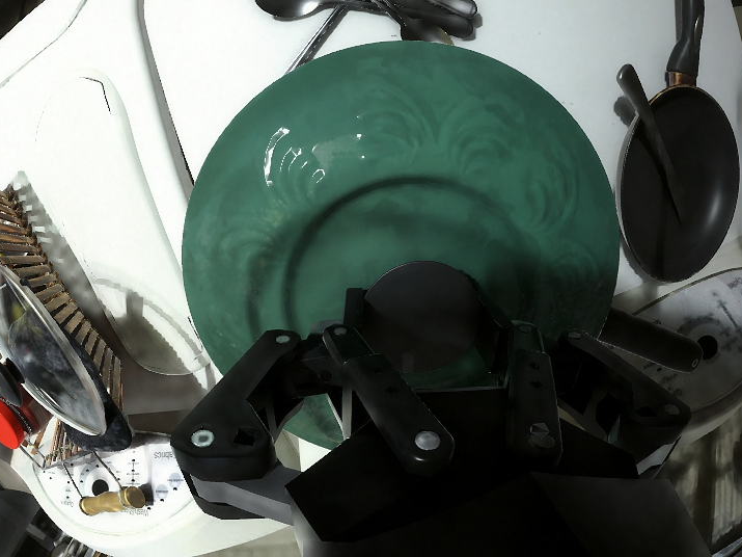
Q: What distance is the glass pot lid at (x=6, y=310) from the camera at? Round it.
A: Looks like 19 centimetres.
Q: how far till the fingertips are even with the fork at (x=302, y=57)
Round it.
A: That'd be 14 centimetres.
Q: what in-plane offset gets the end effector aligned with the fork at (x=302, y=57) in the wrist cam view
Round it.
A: Move 7 centimetres left and 14 centimetres up to align with the fork at (x=302, y=57).
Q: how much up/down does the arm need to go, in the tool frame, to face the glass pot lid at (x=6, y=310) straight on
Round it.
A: I'd say 3 centimetres down.
